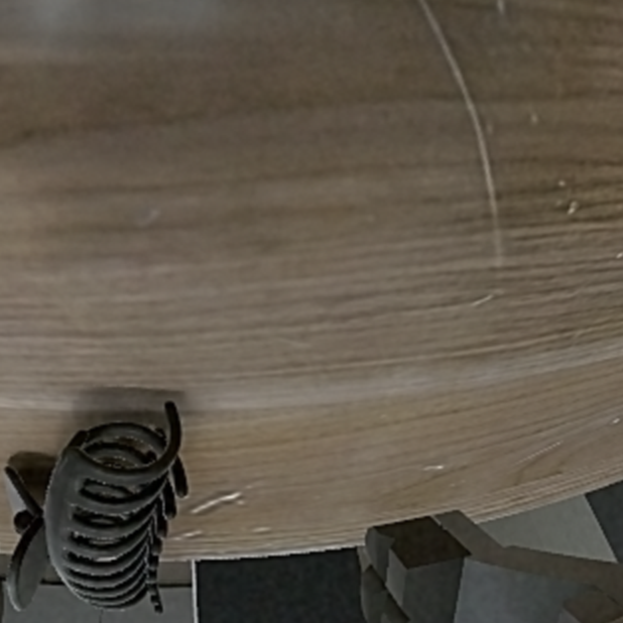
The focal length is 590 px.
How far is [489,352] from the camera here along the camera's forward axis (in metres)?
0.186

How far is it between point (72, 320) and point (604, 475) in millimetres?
272

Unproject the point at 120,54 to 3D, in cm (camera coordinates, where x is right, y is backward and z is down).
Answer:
(-3.6, -10.2, -4.9)

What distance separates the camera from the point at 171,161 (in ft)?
0.393

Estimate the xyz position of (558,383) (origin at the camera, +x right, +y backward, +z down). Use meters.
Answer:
(0.093, -0.210, 0.030)

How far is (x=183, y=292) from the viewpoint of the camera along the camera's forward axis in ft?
0.471

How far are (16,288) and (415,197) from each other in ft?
0.329

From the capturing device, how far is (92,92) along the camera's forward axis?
0.105 metres

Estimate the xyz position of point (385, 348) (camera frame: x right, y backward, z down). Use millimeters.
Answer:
(22, -173, 11)

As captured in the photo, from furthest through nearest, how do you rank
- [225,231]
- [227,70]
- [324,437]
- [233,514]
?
[233,514] → [324,437] → [225,231] → [227,70]

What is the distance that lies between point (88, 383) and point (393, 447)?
108 millimetres

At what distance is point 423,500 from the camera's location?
0.244m

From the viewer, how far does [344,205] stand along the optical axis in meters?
0.137

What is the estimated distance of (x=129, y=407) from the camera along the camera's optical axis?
169 millimetres

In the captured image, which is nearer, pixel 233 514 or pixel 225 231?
pixel 225 231

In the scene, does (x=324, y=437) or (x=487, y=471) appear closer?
(x=324, y=437)

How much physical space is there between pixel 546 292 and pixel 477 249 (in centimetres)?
3.6

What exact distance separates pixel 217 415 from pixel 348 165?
0.288ft

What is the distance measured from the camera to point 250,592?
18.27 inches

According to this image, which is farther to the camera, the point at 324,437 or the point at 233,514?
the point at 233,514

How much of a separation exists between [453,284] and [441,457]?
8.8cm

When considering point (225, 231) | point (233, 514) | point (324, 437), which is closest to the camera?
point (225, 231)

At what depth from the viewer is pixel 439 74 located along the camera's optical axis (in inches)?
4.74
